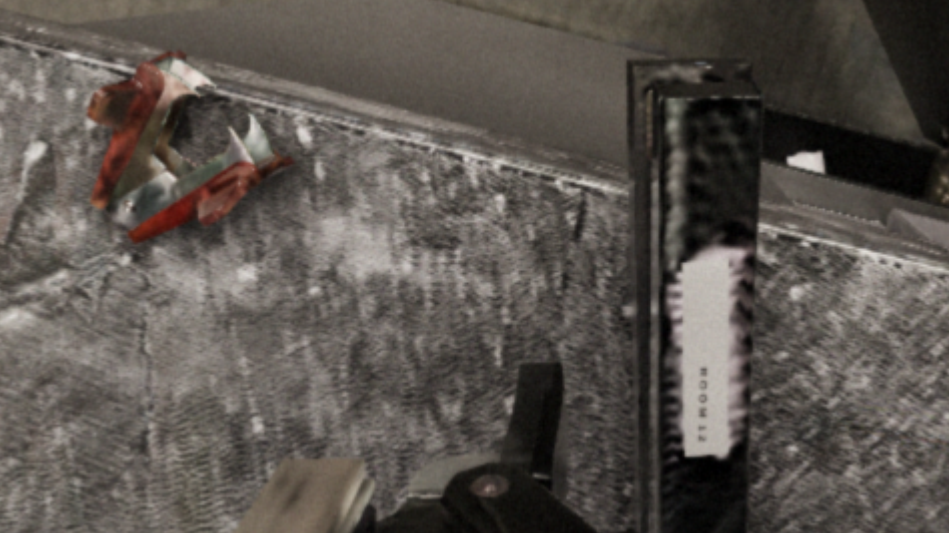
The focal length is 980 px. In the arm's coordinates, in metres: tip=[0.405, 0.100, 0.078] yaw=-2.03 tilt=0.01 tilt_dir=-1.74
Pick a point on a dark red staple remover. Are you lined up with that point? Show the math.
Dark red staple remover: at (139, 145)
Where the gripper would land: (717, 255)
Offset right in the picture: about -0.158 m
Offset up in the picture: about 0.024 m
Picture right, in the arm's axes = (cos(yaw), sin(yaw)) = (cos(-2.03), sin(-2.03)) = (-0.443, -0.896)
Picture up, in the arm's axes = (-sin(yaw), cos(yaw)) = (0.896, -0.443)
Move = offset right * picture right + offset up * picture up = -0.158 * (-0.443, -0.896) + 0.024 * (0.896, -0.443) = (0.091, 0.131) m
New position = tip + move = (0.405, 0.100) + (0.091, 0.131) = (0.496, 0.231) m
Distance to move = sqrt(0.091^2 + 0.131^2) = 0.160 m
Lined up (within 0.02 m)? 0.160 >= 0.02, so no
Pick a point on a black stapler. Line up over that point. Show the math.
Black stapler: at (713, 139)
Where the gripper would land: (717, 255)
Offset right in the picture: about -0.002 m
Offset up in the picture: about 0.031 m
Picture right, in the arm's axes = (cos(yaw), sin(yaw)) = (cos(-2.03), sin(-2.03)) = (-0.443, -0.896)
Picture up, in the arm's axes = (-sin(yaw), cos(yaw)) = (0.896, -0.443)
Move = offset right * picture right + offset up * picture up = -0.002 * (-0.443, -0.896) + 0.031 * (0.896, -0.443) = (0.029, -0.012) m
New position = tip + move = (0.405, 0.100) + (0.029, -0.012) = (0.434, 0.088) m
Distance to move = sqrt(0.029^2 + (-0.012)^2) = 0.031 m
Lined up before moving (within 0.02 m)? 0.031 >= 0.02, so no
